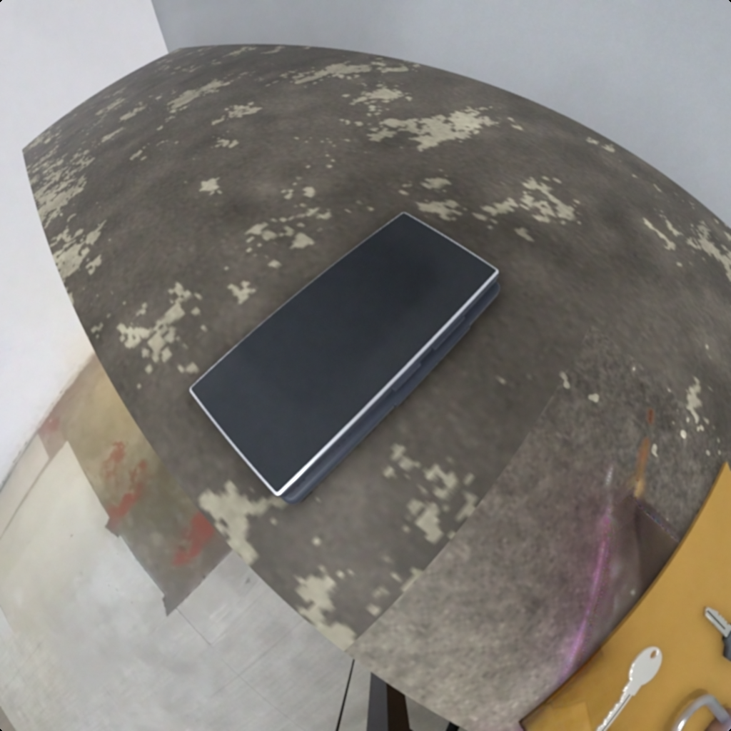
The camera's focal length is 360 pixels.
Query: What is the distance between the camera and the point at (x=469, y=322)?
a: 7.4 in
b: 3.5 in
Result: a
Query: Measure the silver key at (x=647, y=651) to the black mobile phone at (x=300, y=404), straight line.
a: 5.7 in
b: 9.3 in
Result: b
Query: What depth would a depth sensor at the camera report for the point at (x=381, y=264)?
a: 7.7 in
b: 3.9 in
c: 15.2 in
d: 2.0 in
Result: a
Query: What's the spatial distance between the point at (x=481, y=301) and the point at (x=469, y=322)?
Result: 0.6 in
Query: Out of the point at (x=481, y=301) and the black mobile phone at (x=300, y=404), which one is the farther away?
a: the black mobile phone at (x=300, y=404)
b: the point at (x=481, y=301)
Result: b
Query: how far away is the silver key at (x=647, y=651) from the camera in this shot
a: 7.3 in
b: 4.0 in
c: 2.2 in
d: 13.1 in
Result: b
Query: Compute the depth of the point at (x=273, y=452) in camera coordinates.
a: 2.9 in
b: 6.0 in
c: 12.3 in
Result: b
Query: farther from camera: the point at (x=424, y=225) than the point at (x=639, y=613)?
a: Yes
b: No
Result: a
